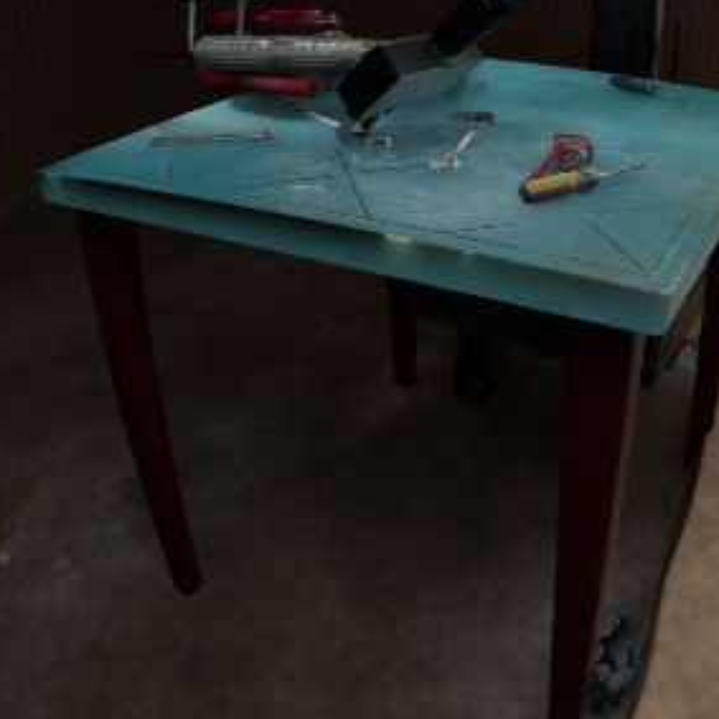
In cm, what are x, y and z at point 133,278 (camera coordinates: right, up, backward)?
(-29.9, 10.2, -97.4)

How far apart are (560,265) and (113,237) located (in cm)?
58.9

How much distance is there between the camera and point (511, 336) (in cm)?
141.9

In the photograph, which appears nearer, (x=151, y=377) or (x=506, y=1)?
(x=506, y=1)

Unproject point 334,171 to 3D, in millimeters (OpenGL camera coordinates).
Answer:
(-30, 197, -792)

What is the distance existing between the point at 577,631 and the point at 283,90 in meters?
0.849

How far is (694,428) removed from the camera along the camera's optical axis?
134.2 centimetres

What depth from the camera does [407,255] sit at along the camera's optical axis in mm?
639

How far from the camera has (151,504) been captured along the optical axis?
117.7 centimetres

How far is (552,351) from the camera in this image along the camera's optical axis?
4.500ft

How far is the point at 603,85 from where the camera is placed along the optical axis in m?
1.104

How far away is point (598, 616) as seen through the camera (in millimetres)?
797

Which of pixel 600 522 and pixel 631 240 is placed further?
pixel 600 522

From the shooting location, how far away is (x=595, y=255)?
585mm

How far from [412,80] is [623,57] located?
849mm

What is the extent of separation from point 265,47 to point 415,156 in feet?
0.848

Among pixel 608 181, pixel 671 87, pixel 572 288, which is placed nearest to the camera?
pixel 572 288
